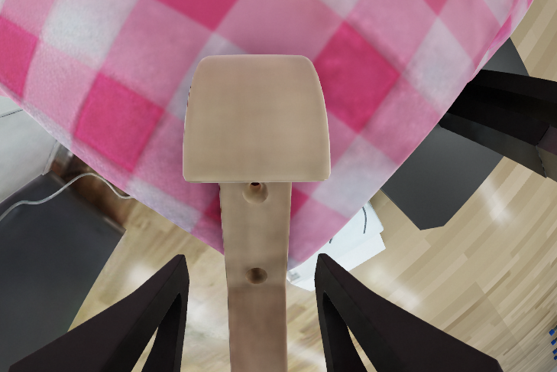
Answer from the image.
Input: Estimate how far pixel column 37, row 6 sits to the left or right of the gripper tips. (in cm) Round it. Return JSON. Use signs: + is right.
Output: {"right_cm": -8}
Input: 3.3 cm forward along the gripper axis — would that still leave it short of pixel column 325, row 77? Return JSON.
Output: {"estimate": false}
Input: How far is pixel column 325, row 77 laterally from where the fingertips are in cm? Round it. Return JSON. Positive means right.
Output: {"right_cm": 3}
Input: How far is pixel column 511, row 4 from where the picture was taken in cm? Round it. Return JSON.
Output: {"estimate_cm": 8}
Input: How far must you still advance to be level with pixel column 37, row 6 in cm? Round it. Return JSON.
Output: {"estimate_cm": 2}
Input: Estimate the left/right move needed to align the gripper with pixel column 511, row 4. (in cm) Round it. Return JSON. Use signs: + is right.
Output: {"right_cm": 12}
